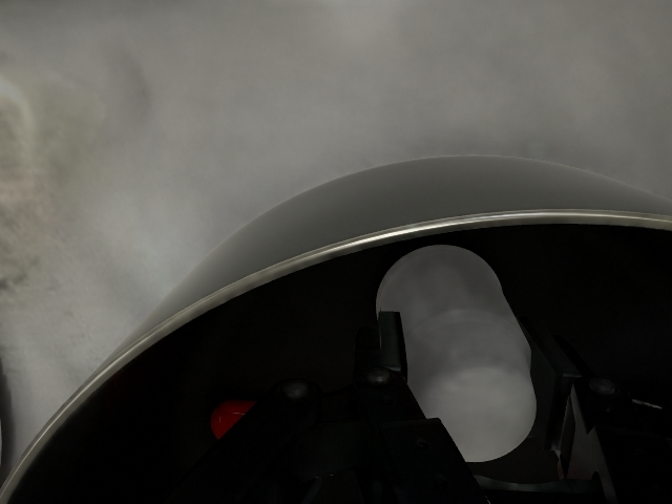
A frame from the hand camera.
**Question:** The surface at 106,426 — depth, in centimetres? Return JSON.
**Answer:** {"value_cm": 16.6}

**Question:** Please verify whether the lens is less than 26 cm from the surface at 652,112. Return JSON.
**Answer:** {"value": true}

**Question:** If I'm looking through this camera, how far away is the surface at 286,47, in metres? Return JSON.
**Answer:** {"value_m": 0.174}

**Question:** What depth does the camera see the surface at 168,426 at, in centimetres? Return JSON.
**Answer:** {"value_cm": 20.9}

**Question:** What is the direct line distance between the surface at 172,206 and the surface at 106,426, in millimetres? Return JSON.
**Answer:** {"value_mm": 76}

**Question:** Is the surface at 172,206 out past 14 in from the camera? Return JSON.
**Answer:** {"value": false}

